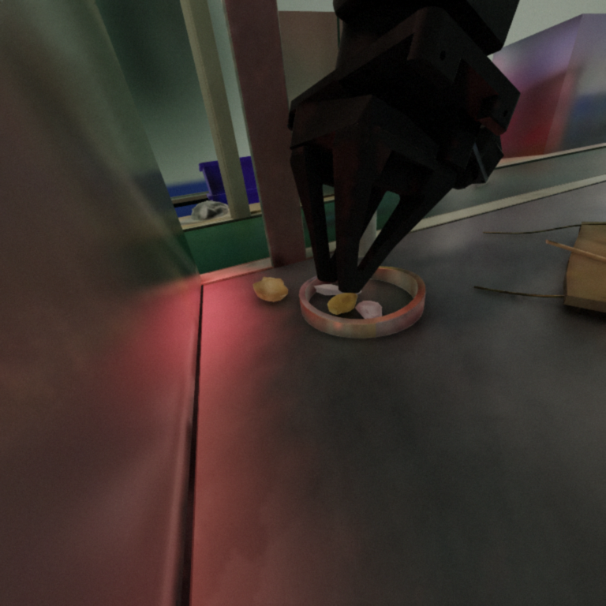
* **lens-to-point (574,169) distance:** 61 centimetres.
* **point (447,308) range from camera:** 16 centimetres.
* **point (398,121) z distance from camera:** 10 centimetres.
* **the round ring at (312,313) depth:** 15 centimetres.
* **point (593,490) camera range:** 7 centimetres.
